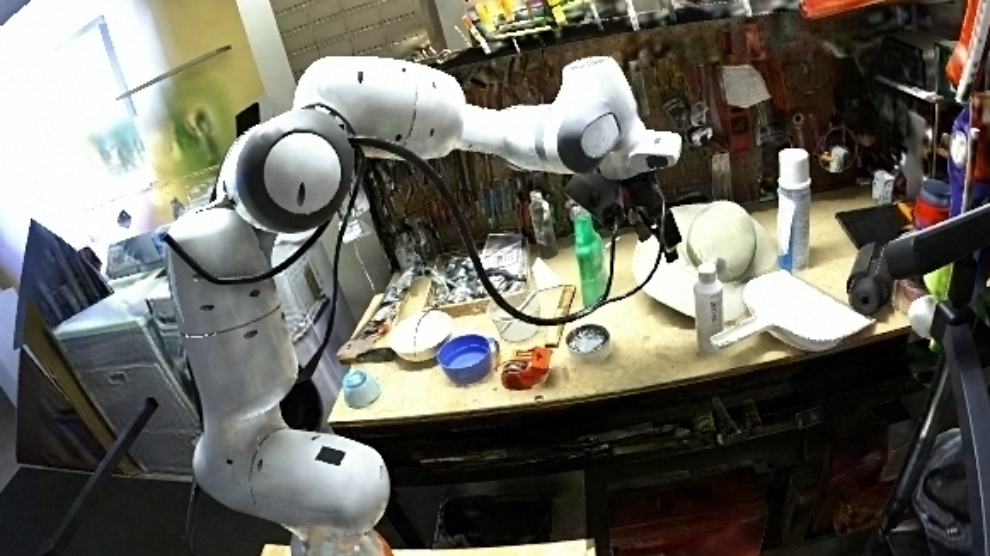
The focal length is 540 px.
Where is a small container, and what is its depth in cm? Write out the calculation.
Location: (587, 341)
Edges: (567, 347), (609, 341)
Span in pixels = sqrt((609 - 567)^2 + (347 - 341)^2) = 42 px
True span ≈ 8.3 cm
Depth = focal length * true span / span in pixels = 540 * 8.3 / 42 = 106.7 cm
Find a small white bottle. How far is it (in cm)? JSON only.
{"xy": [706, 299], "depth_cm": 86.9}
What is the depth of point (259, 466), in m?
0.50
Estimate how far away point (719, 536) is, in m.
1.08
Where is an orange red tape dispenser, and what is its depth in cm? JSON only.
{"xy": [523, 369], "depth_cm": 97.2}
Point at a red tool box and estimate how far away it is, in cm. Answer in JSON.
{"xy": [677, 522], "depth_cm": 110.5}
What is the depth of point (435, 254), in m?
1.49
